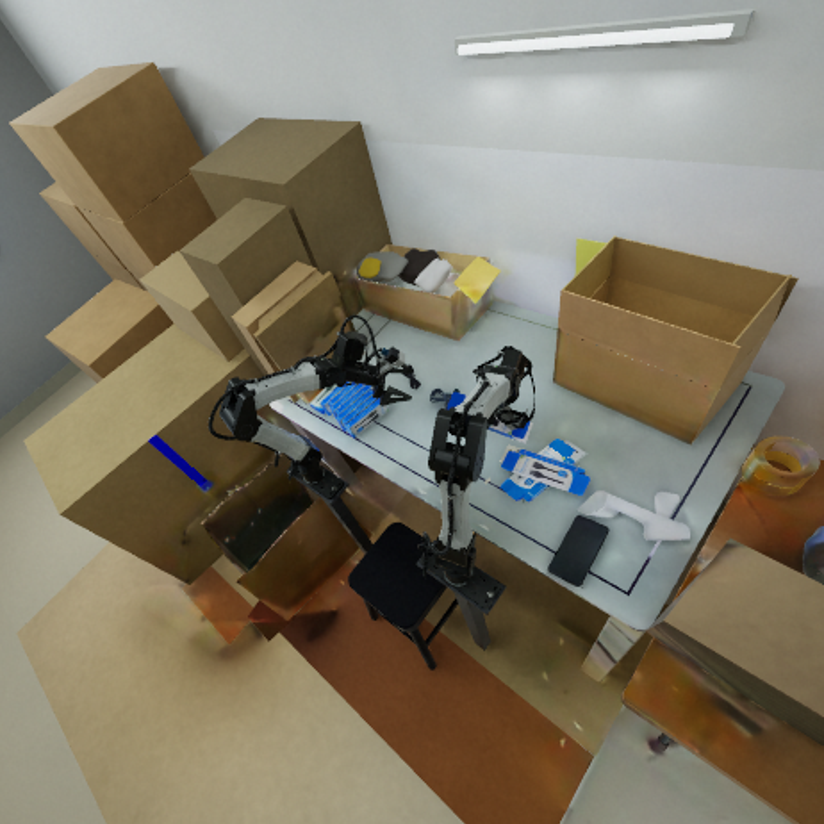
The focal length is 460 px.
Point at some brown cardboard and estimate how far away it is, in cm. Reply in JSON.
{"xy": [767, 642], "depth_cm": 78.4}
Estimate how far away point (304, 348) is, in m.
1.475
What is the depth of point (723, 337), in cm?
116.0
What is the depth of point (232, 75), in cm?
169.4
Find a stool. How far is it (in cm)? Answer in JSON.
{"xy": [400, 580], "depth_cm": 148.1}
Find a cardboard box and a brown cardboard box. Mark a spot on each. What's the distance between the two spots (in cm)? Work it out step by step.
Cardboard box: at (302, 273), depth ≈ 143.2 cm
Brown cardboard box: at (425, 280), depth ≈ 151.4 cm
Difference in the image plane ≈ 39.7 cm
Depth difference = 151.4 − 143.2 = 8.2 cm
Straight-line distance = √(difference in the image plane² + depth difference²) = √(39.7² + 8.2²) = 40.5 cm
